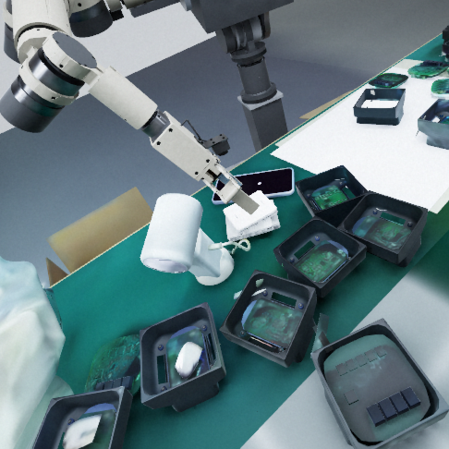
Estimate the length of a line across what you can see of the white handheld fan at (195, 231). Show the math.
Actual size ≈ 8.5 cm
Edge pixels: (183, 272), (202, 208)
Size in pixels = √((202 - 183)² + (272 - 208)²) = 67 px
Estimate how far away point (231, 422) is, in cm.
35.5
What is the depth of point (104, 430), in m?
0.359
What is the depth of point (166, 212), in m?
0.398
